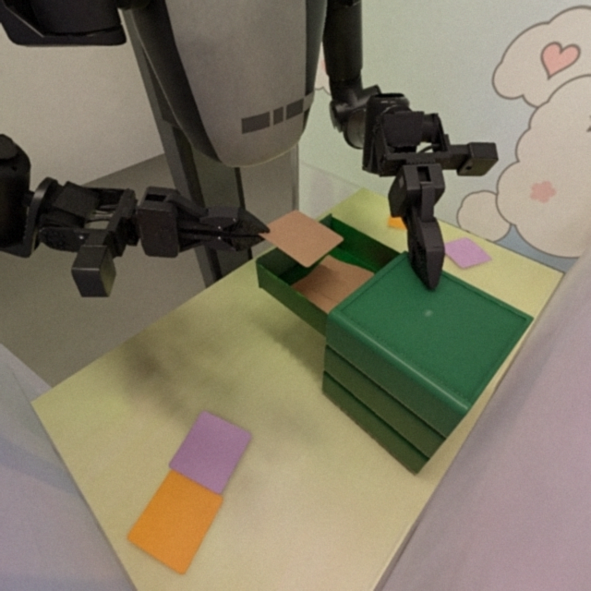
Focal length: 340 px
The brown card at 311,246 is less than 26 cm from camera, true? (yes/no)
No
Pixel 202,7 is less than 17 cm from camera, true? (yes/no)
No
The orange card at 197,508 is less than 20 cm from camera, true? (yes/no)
No
